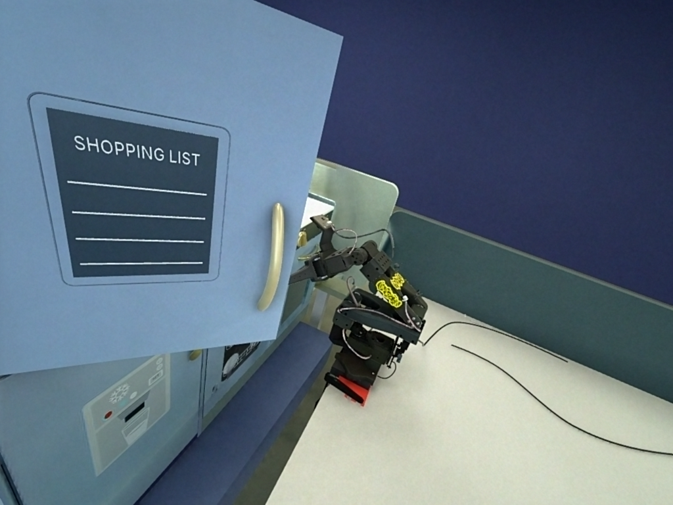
what is distance of pixel (x=395, y=332) to the camera
The distance between the lens and pixel (x=395, y=332) is 50.4 centimetres.

How much farther than pixel (x=113, y=333) is pixel (x=552, y=400) from the camera?
The depth of pixel (x=552, y=400) exceeds that of pixel (x=113, y=333) by 38.4 centimetres.

If you measured straight from pixel (x=255, y=156) to pixel (x=568, y=381) with a ruler, what would you get?
Pixel (x=568, y=381) lies at a distance from pixel (x=255, y=156) of about 87.1 centimetres.

please estimate depth for pixel (x=255, y=156)
The distance from the camera to pixel (x=255, y=156) is 24.4 centimetres.

Depth-wise, which is further back, pixel (x=568, y=381) or pixel (x=236, y=16)?
In terms of distance to the camera, between pixel (x=568, y=381) and pixel (x=236, y=16) the larger belongs to pixel (x=568, y=381).

Given 80 centimetres, is pixel (x=382, y=467) nearer the camera than that? (Y/N)
Y

How far are pixel (x=552, y=400) and pixel (x=113, y=333) from each other?
Between pixel (x=552, y=400) and pixel (x=113, y=333), the distance is 80.6 centimetres.

